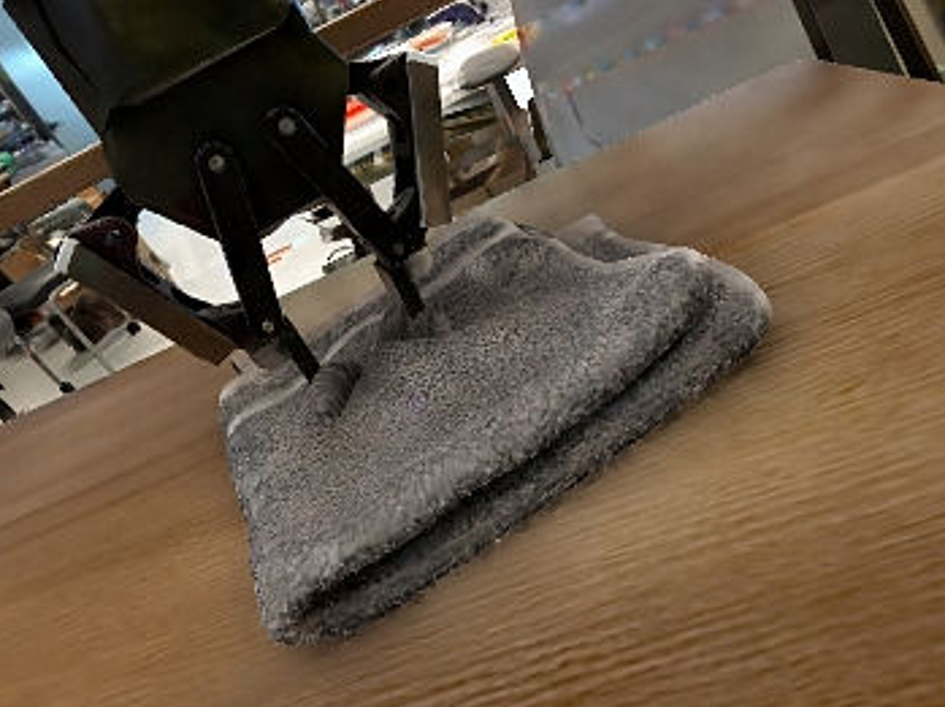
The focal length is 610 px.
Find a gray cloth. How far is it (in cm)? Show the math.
Pixel: (385, 480)
Endpoints: (246, 523), (695, 251)
Size in pixels = √((695 - 246)² + (523 - 251)²) = 525 px
Actual size ≈ 16.5 cm
Distance = focal length · actual size / size in pixels = 610 · 16.5 / 525 = 19.2 cm
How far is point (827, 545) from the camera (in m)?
0.14
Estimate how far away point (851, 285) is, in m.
0.20
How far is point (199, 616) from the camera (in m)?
0.21
